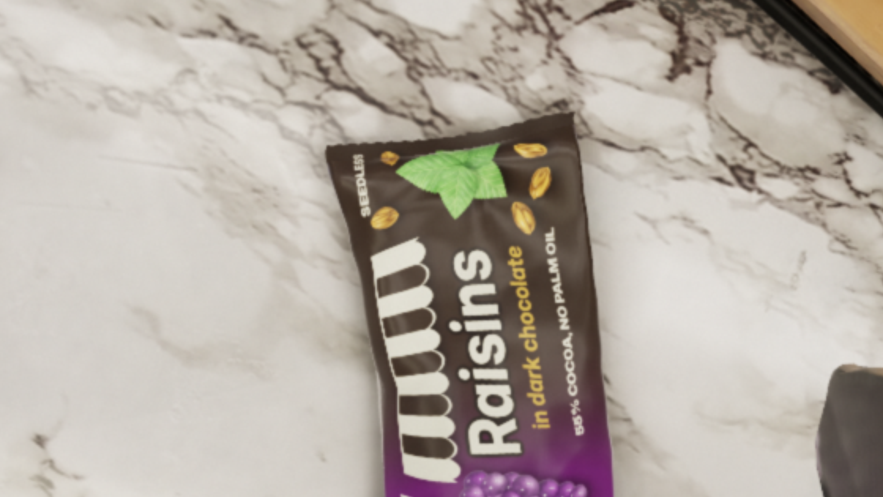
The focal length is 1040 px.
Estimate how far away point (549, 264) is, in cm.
25.2
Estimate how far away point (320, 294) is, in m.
0.258
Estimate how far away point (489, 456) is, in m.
0.246
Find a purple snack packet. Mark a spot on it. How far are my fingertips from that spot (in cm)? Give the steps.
Where the fingertips would meet: at (391, 333), depth ≈ 8.9 cm
Purple snack packet: at (508, 469), depth ≈ 24.8 cm
Ahead = object depth − fingertip depth = 24.8 − 8.9 = 15.9 cm
Right of the fingertips ≈ 1.0 cm
Down from the fingertips ≈ 4.0 cm
Distance = √(ahead² + right² + down²) = √(15.9² + 1.0² + 4.0²) = 16.4 cm
